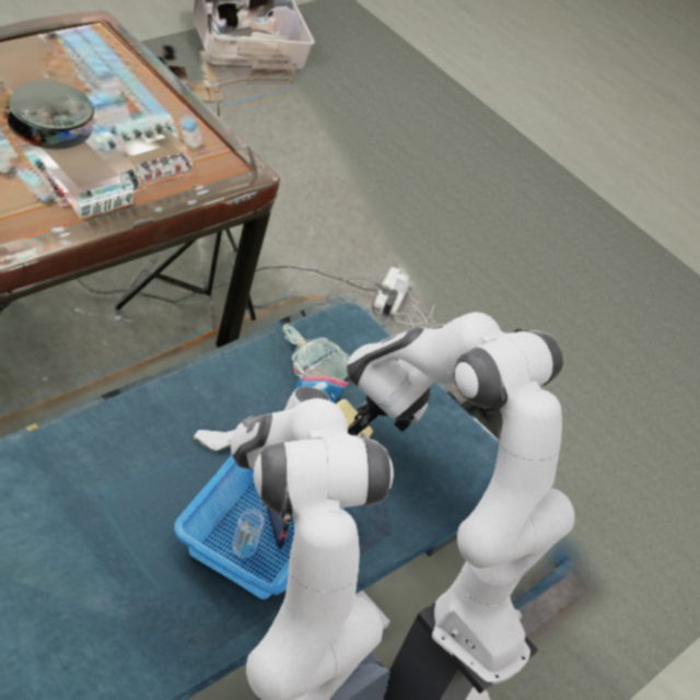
At what distance from the camera does the clear jar located at (247,538) appear?
Options: 1.20 meters | 1.69 meters | 2.38 meters
Answer: 2.38 meters
At what distance from the camera does the white packet located at (225,440) appear?
Options: 1.27 meters | 2.63 meters
Answer: 2.63 meters
At what distance from the camera does the blue basket located at (208,496) appear?
Options: 0.46 meters | 0.80 meters | 1.39 meters | 2.41 meters
Answer: 2.41 meters
